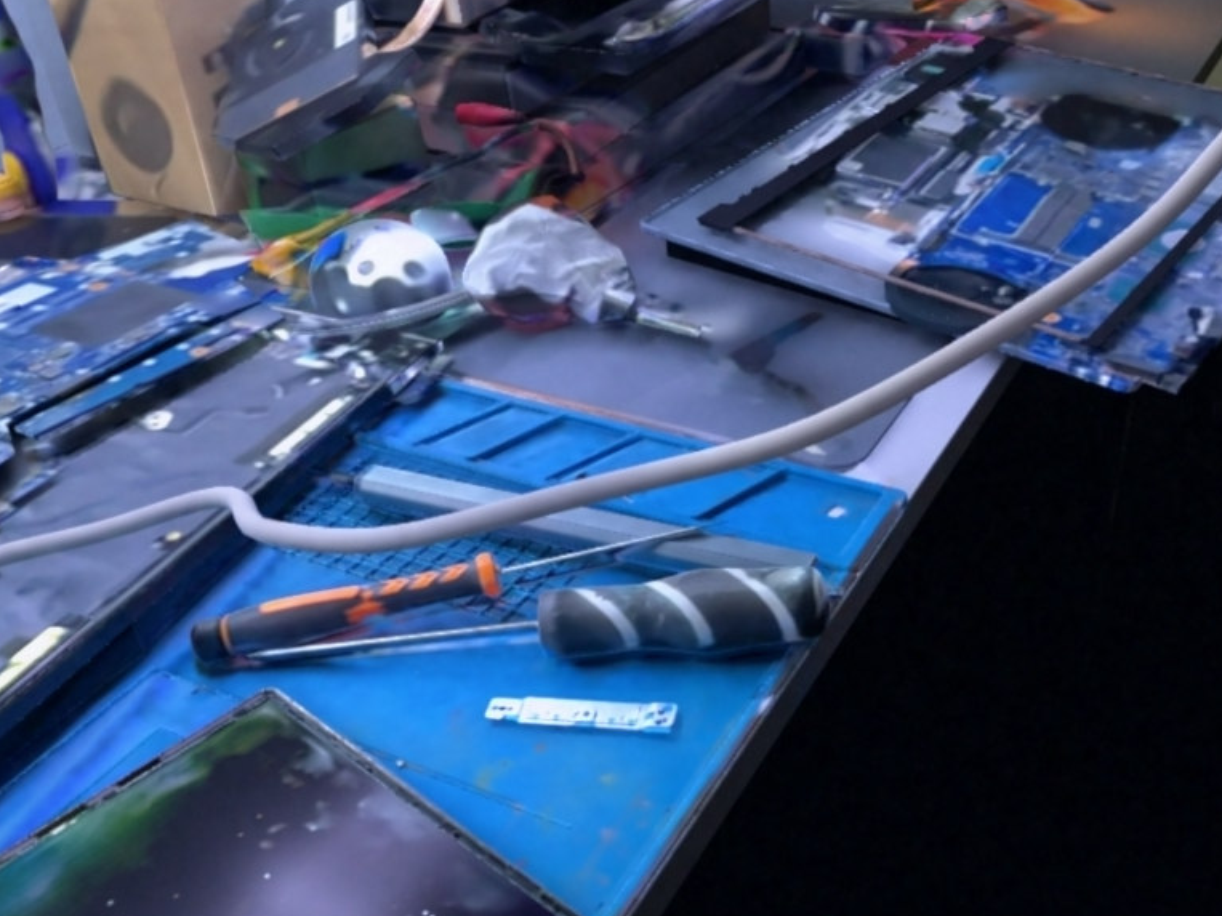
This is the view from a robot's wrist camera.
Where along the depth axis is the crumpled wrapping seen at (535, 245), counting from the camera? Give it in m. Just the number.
0.568

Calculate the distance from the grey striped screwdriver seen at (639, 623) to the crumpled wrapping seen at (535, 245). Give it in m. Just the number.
0.257

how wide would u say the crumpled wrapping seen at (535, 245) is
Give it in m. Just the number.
0.072

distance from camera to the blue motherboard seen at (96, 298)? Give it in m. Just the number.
0.543

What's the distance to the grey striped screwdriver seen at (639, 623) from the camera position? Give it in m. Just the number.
0.386

